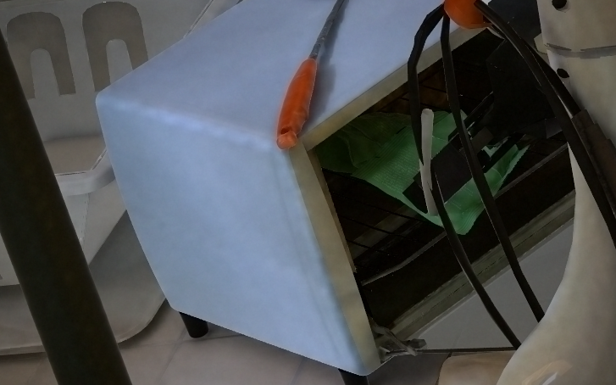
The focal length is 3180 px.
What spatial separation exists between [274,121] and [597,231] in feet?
2.21

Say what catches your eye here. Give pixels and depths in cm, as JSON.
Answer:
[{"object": "oven rack", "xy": [382, 273], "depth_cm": 215.0}]

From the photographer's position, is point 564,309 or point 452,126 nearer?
point 564,309

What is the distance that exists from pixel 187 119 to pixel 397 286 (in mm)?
198

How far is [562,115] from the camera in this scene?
1418 mm

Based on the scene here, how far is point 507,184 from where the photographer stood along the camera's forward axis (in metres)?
2.22

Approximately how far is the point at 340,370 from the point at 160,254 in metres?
0.18

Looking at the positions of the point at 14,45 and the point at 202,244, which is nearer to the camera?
the point at 202,244

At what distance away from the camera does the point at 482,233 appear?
2251 mm

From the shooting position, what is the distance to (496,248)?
2213 millimetres

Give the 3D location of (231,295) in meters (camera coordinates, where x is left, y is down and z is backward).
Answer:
(0.053, 0.072, -2.212)

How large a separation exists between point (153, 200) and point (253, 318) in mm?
109

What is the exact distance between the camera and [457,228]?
210.7cm

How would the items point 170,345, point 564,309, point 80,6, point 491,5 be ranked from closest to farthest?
point 564,309 → point 491,5 → point 170,345 → point 80,6

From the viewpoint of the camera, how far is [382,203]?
2.34 metres

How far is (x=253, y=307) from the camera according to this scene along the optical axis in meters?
2.20

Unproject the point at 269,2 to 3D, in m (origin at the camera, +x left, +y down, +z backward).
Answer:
(0.027, -0.136, -2.280)

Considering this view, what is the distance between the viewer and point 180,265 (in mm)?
2246
